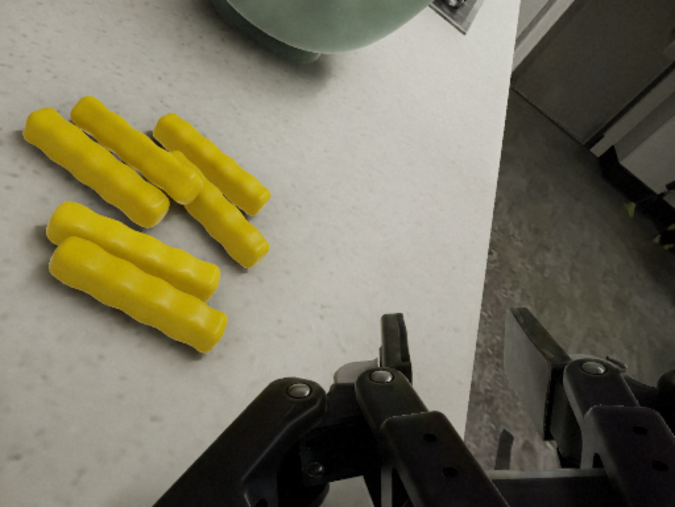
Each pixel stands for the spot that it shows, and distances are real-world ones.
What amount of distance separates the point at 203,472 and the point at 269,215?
0.484 feet

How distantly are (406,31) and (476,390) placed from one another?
1389 mm

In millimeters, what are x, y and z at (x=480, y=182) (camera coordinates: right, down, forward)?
(99, -49, 384)

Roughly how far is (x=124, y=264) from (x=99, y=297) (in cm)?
1.2

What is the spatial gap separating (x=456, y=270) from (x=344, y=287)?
0.277 feet

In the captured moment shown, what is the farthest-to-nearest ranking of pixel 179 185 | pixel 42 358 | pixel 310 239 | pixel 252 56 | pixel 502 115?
pixel 502 115 → pixel 252 56 → pixel 310 239 → pixel 179 185 → pixel 42 358

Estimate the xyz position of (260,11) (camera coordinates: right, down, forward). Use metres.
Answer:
(-0.041, -0.128, 0.295)

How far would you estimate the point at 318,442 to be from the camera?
11.8 centimetres

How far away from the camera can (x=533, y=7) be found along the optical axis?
1566mm

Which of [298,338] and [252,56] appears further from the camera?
[252,56]

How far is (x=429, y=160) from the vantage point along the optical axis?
0.360 metres

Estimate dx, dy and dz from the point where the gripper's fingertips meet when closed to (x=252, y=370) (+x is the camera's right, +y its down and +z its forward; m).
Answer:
(-0.062, 0.012, 0.006)

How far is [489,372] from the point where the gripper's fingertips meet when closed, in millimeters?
1731

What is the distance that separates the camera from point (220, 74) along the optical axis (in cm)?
28.4

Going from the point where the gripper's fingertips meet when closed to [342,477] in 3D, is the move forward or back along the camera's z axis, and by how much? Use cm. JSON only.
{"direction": "back", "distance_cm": 5.0}

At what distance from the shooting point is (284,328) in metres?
0.197

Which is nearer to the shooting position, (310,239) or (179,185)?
(179,185)

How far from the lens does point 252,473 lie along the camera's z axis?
9.6cm

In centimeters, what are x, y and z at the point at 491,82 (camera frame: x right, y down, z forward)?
(15.8, -17.5, 57.2)

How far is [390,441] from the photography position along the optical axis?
0.098 metres

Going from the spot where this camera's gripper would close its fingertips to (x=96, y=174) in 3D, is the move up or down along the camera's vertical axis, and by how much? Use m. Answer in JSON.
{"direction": "up", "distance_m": 0.051}

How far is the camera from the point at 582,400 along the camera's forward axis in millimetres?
112

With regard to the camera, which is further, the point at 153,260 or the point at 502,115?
the point at 502,115

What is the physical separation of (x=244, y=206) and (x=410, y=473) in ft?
0.495

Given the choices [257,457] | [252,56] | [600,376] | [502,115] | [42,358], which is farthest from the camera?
[502,115]

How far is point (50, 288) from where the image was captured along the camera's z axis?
0.517 feet

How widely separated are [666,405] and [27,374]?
0.149 m
